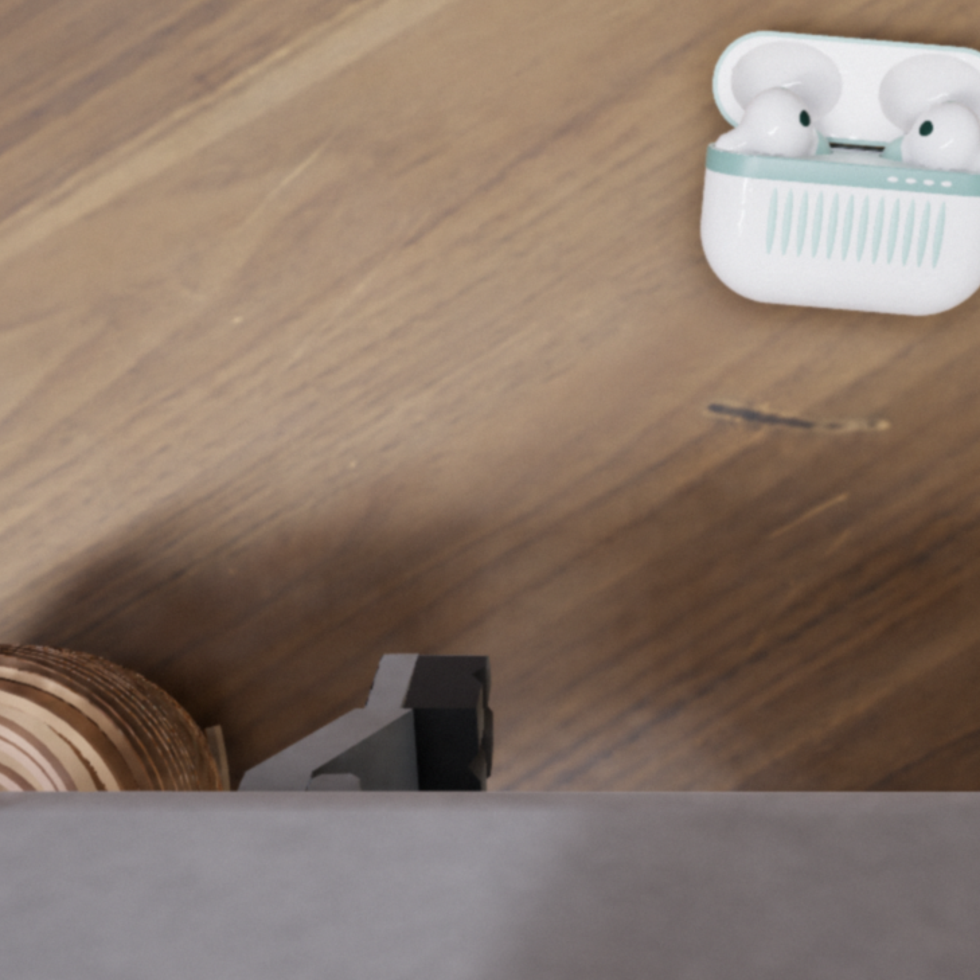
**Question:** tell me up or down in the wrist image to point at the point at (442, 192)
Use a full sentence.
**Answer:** The gripper, to aim squarely at the point at (442, 192), must move in the image up.

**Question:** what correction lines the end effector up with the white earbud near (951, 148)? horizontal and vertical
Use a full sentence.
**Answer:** Aiming the tool tip at the white earbud near (951, 148) without moving forward requires 4.2 cm to the right and 5.8 cm up.

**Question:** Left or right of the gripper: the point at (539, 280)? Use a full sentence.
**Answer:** In this image, the point at (539, 280) sits on the gripper's left.

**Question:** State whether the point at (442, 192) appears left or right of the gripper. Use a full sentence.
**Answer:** In this image, the point at (442, 192) sits on the gripper's left.

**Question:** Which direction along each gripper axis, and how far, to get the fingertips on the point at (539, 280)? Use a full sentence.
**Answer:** You'd move 4.0 cm to the left, 2.7 cm up and 12.6 cm forward.

